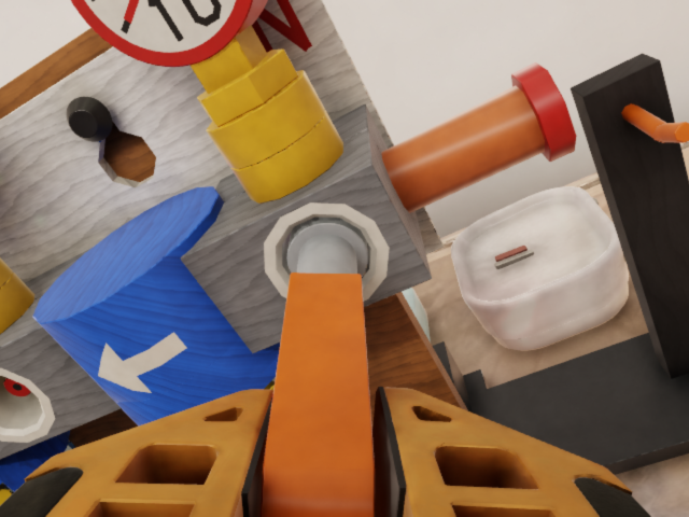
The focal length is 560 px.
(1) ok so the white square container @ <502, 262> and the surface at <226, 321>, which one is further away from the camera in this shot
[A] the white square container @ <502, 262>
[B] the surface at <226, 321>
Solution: A
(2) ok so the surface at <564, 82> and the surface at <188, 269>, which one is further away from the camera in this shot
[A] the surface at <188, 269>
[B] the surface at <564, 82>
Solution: B
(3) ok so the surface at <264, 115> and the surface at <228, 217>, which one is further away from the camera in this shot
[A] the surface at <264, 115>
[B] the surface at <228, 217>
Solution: B
